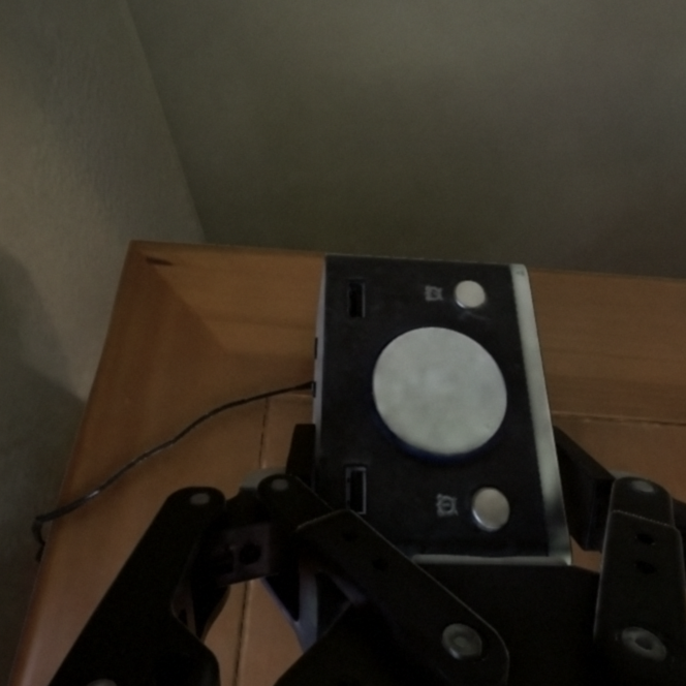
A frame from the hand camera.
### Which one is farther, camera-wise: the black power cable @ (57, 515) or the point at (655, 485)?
black power cable @ (57, 515)

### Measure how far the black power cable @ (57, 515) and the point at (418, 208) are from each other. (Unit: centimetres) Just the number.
51.5

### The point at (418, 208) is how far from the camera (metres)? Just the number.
0.586

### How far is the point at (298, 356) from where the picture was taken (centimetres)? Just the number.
22.2

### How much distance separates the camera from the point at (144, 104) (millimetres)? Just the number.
420

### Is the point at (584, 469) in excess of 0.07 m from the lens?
yes

